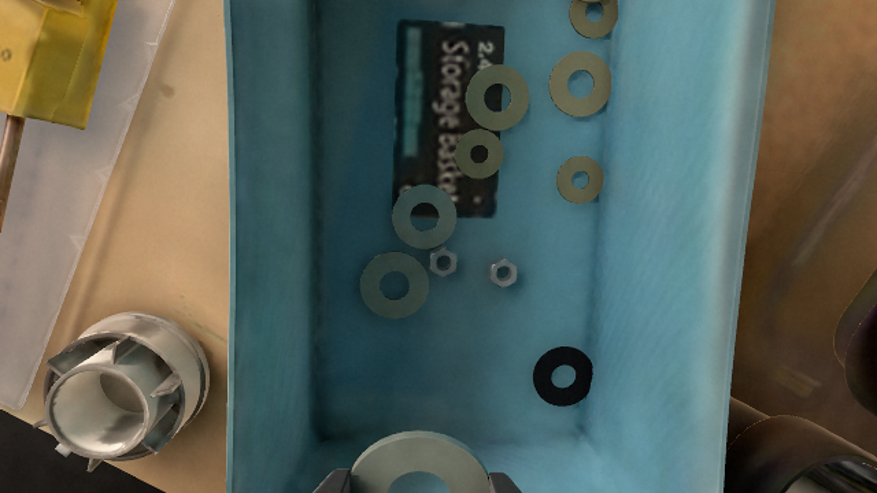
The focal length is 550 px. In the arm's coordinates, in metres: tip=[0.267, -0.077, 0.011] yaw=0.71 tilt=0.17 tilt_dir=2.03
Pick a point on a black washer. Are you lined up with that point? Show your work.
Black washer: at (550, 358)
Spot straight below the gripper: (410, 318)
Error right in the image ≈ 0.054 m
Error up in the image ≈ -0.015 m
Image right, in the arm's axes = (cos(yaw), sin(yaw)) = (cos(0.71), sin(0.71)) = (0.758, 0.652)
Image up, in the arm's axes = (-sin(yaw), cos(yaw)) = (-0.652, 0.758)
Move = error right × image right + error up × image up = 0.054 × (0.758, 0.652) + (-0.015) × (-0.652, 0.758) = (0.051, 0.024) m
Goal = tip + move = (0.267, -0.077) + (0.051, 0.024) = (0.318, -0.053) m
Distance to move = √(0.051² + 0.024²) = 0.056 m
Lined up (within 0.02 m)? 0.056 ≥ 0.02, so no
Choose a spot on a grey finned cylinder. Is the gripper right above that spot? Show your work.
Grey finned cylinder: at (114, 384)
Spot straight below the gripper: (410, 318)
Error right in the image ≈ -0.109 m
Error up in the image ≈ -0.027 m
Image right, in the arm's axes = (cos(yaw), sin(yaw)) = (cos(0.71), sin(0.71)) = (0.758, 0.652)
Image up, in the arm's axes = (-sin(yaw), cos(yaw)) = (-0.652, 0.758)
Move = error right × image right + error up × image up = -0.109 × (0.758, 0.652) + (-0.027) × (-0.652, 0.758) = (-0.065, -0.092) m
Goal = tip + move = (0.267, -0.077) + (-0.065, -0.092) = (0.202, -0.169) m
Distance to move = √((-0.065)² + (-0.092)²) = 0.113 m
Lined up (within 0.02 m)? 0.113 ≥ 0.02, so no
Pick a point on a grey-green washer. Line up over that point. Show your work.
Grey-green washer: at (436, 195)
Spot straight below the gripper: (410, 318)
Error right in the image ≈ 0.009 m
Error up in the image ≈ 0.047 m
Image right, in the arm's axes = (cos(yaw), sin(yaw)) = (cos(0.71), sin(0.71)) = (0.758, 0.652)
Image up, in the arm's axes = (-sin(yaw), cos(yaw)) = (-0.652, 0.758)
Move = error right × image right + error up × image up = 0.009 × (0.758, 0.652) + 0.047 × (-0.652, 0.758) = (-0.024, 0.041) m
Goal = tip + move = (0.267, -0.077) + (-0.024, 0.041) = (0.243, -0.036) m
Distance to move = √((-0.024)² + 0.041²) = 0.048 m
Lined up already (within 0.02 m)? 0.048 ≥ 0.02, so no
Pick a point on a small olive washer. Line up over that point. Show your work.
Small olive washer: at (487, 166)
Spot straight below the gripper: (410, 318)
Error right in the image ≈ 0.026 m
Error up in the image ≈ 0.058 m
Image right, in the arm's axes = (cos(yaw), sin(yaw)) = (cos(0.71), sin(0.71)) = (0.758, 0.652)
Image up, in the arm's axes = (-sin(yaw), cos(yaw)) = (-0.652, 0.758)
Move = error right × image right + error up × image up = 0.026 × (0.758, 0.652) + 0.058 × (-0.652, 0.758) = (-0.018, 0.061) m
Goal = tip + move = (0.267, -0.077) + (-0.018, 0.061) = (0.249, -0.016) m
Distance to move = √((-0.018)² + 0.061²) = 0.064 m
Lined up already (within 0.02 m)? 0.064 ≥ 0.02, so no
